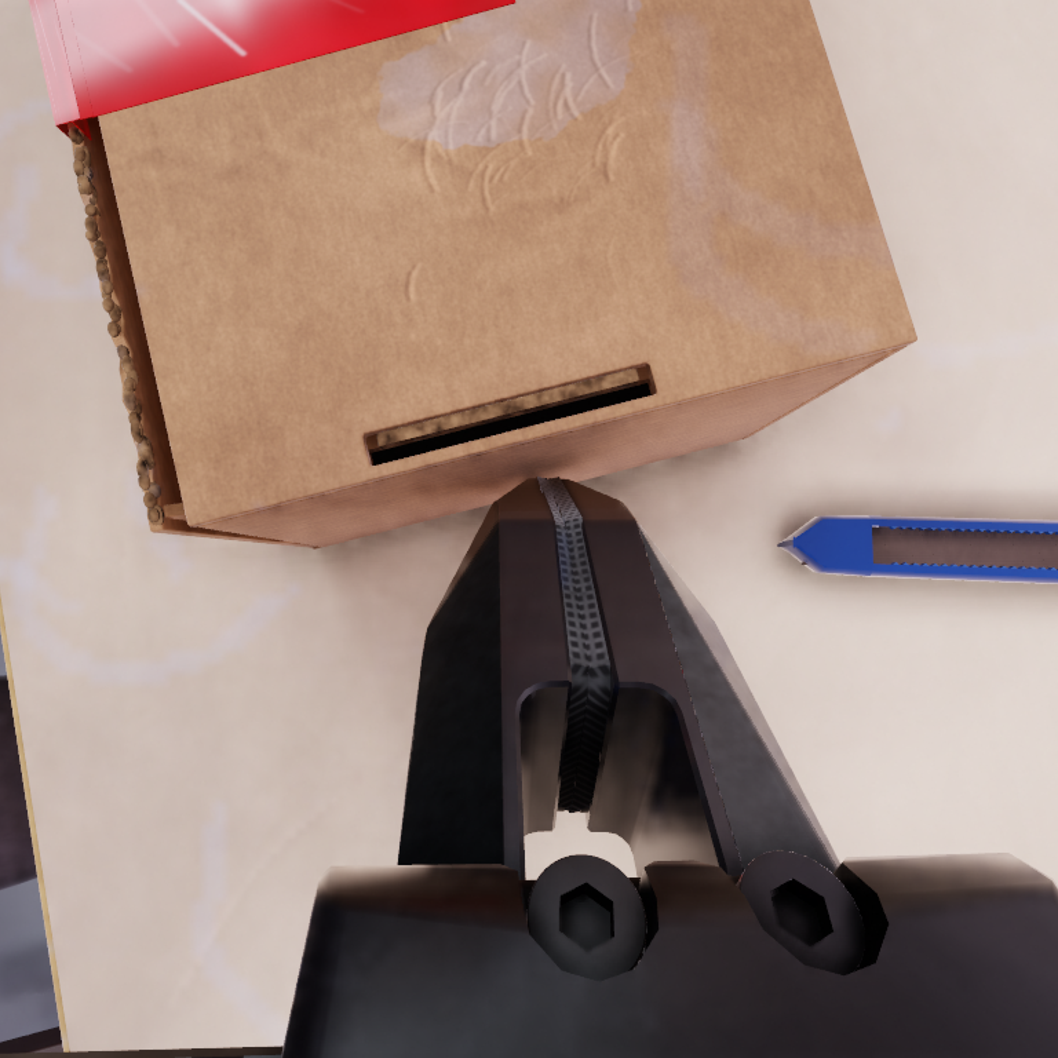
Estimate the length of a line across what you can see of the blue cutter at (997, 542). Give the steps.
Physical size ≈ 1.3 cm
Edge pixels: (996, 581), (998, 519)
Apparent size = √((998 - 996)² + (581 - 519)²) = 62 px
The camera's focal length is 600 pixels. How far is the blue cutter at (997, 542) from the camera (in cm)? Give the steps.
Distance = focal length · physical size / apparent size = 600 · 1.3 / 62 = 12.6 cm
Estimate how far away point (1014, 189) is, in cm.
13.9
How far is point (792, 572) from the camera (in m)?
0.131
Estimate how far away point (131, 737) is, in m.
0.127
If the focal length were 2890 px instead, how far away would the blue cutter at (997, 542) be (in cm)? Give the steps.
Distance = focal length · physical size / apparent size = 2890 · 1.3 / 62 = 60.6 cm
